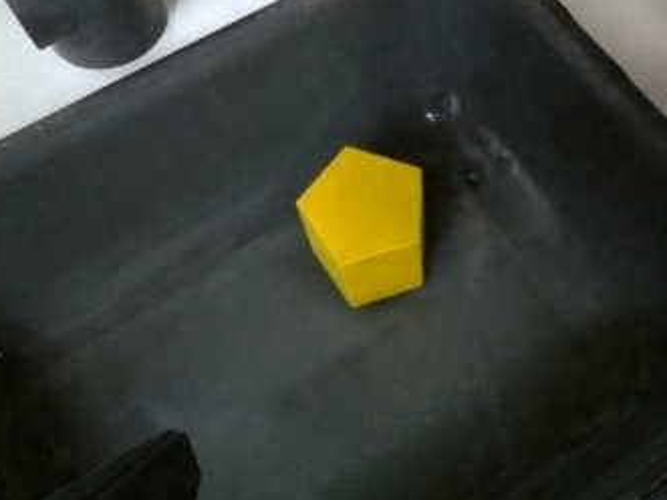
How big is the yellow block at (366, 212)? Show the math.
Real span ≈ 5.3 cm
Endpoints: (345, 147), (394, 294)
Apparent span = √((394 − 345)² + (294 − 147)²) = 155 px
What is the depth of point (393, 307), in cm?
28.5
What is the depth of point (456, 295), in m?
0.287
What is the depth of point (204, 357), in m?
0.275
